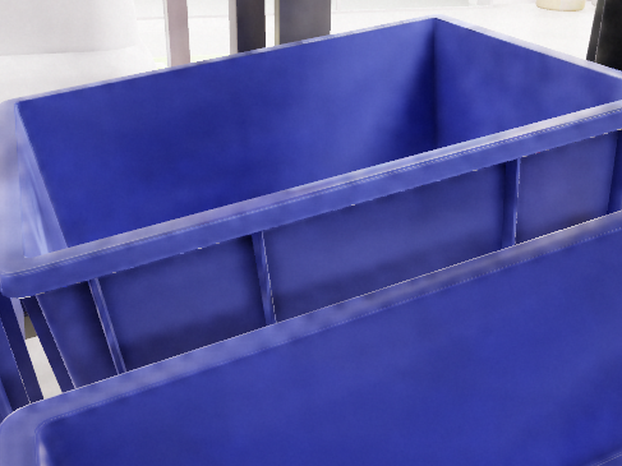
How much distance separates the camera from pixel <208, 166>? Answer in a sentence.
It's about 76.6 centimeters away.
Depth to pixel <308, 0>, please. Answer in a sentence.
Its depth is about 80.1 centimeters.
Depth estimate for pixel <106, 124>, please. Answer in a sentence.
Pixel <106, 124> sits about 71.0 centimeters away.
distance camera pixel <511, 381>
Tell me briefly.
Around 37.2 centimeters.
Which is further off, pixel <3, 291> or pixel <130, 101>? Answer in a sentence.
Pixel <130, 101> is deeper.
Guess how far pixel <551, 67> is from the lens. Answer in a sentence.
The camera is 62.6 centimeters from pixel <551, 67>.
